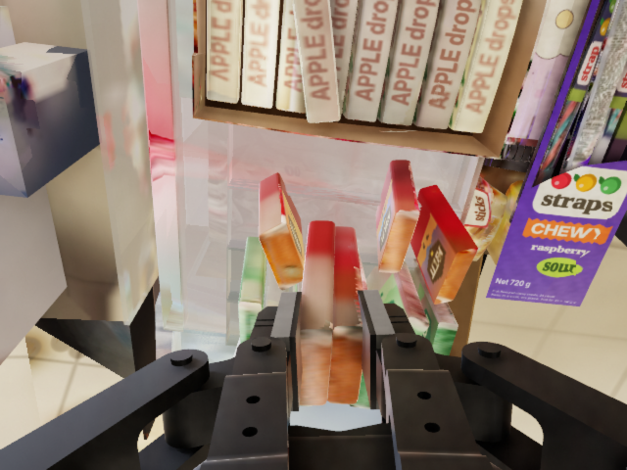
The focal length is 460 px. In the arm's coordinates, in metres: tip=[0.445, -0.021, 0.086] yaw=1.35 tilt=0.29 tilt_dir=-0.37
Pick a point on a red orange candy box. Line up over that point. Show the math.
Red orange candy box: at (282, 211)
Going straight down, the gripper lands at: (332, 243)
Error right in the image ≈ -0.025 m
Error up in the image ≈ 0.000 m
Image right, in the arm's axes = (cos(yaw), sin(yaw)) = (cos(1.35), sin(1.35)) = (0.219, 0.976)
Image up, in the arm's axes = (-sin(yaw), cos(yaw)) = (-0.976, 0.219)
Move = error right × image right + error up × image up = -0.025 × (0.219, 0.976) + 0.000 × (-0.976, 0.219) = (-0.005, -0.024) m
Goal = tip + move = (0.445, -0.021) + (-0.005, -0.024) = (0.440, -0.045) m
Length of the move = √((-0.005)² + (-0.024)²) = 0.025 m
Already lined up (within 0.02 m)? 0.025 ≥ 0.02, so no
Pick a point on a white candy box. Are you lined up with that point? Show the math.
White candy box: at (225, 48)
Going straight down, the gripper lands at: (332, 243)
Error right in the image ≈ -0.051 m
Error up in the image ≈ 0.069 m
Image right, in the arm's axes = (cos(yaw), sin(yaw)) = (cos(1.35), sin(1.35)) = (0.219, 0.976)
Image up, in the arm's axes = (-sin(yaw), cos(yaw)) = (-0.976, 0.219)
Move = error right × image right + error up × image up = -0.051 × (0.219, 0.976) + 0.069 × (-0.976, 0.219) = (-0.079, -0.035) m
Goal = tip + move = (0.445, -0.021) + (-0.079, -0.035) = (0.366, -0.056) m
Length of the move = √((-0.079)² + (-0.035)²) = 0.086 m
Lined up (within 0.02 m)? 0.086 ≥ 0.02, so no
